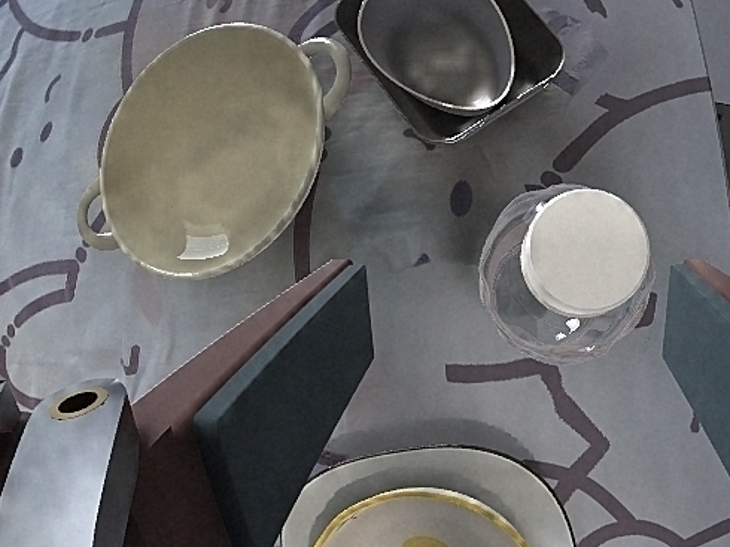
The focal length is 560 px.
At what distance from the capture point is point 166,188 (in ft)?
1.315

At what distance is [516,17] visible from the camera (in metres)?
0.327

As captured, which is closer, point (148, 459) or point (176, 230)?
point (148, 459)

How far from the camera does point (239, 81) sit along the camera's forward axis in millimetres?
391

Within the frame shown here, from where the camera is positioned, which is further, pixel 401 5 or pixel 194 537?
pixel 401 5

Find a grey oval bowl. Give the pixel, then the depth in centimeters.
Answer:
(411, 15), 36.4 centimeters

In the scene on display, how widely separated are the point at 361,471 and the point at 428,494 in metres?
0.053

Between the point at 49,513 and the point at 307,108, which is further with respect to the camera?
the point at 307,108

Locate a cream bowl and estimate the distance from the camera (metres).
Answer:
[182, 146], 0.404 metres

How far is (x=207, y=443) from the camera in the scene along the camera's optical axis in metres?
0.053

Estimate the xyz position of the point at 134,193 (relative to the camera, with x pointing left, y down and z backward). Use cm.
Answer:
(17.4, -6.1, -39.2)

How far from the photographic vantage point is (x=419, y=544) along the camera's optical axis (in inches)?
12.65

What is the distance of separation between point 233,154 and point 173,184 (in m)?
0.052

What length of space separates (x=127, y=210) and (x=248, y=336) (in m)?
0.355

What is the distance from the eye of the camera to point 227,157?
0.394 meters

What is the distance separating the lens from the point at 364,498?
0.337 m

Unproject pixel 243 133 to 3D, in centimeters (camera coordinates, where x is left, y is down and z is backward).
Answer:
(9.1, -10.1, -39.3)

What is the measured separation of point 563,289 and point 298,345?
0.250 feet

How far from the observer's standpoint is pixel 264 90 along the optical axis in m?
0.386
